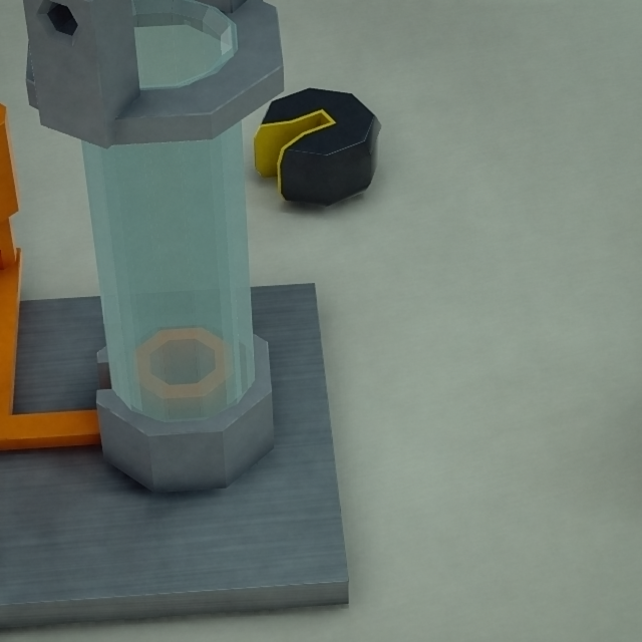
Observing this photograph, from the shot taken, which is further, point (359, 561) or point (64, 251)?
point (64, 251)

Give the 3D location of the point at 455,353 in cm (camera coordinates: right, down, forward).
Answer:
(3.4, 0.8, 46.9)

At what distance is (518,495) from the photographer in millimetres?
433

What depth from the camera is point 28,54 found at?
362 mm

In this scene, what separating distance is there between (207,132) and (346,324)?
0.445 ft

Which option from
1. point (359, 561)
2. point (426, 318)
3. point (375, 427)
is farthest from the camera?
point (426, 318)

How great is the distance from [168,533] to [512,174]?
167 mm

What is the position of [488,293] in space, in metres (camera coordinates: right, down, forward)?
(0.044, -0.007, 0.486)

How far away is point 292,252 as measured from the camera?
0.50m

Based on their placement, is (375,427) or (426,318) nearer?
(375,427)

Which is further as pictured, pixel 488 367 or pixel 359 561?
pixel 488 367

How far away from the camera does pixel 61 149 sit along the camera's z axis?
534 millimetres

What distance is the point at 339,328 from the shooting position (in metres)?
0.48

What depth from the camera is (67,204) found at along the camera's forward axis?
0.52 meters

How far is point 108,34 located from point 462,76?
0.24 meters

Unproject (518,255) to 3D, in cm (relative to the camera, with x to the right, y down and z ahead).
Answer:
(5.3, -1.8, 49.7)

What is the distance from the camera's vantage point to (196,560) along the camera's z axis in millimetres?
408

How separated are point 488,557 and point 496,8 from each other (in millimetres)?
228

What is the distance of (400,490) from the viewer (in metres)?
0.43

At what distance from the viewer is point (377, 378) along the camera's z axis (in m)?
0.46

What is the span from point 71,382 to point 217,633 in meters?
0.08

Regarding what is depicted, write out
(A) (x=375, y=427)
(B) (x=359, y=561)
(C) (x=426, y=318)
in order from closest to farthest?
(B) (x=359, y=561), (A) (x=375, y=427), (C) (x=426, y=318)

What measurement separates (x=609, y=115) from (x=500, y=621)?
0.632 ft
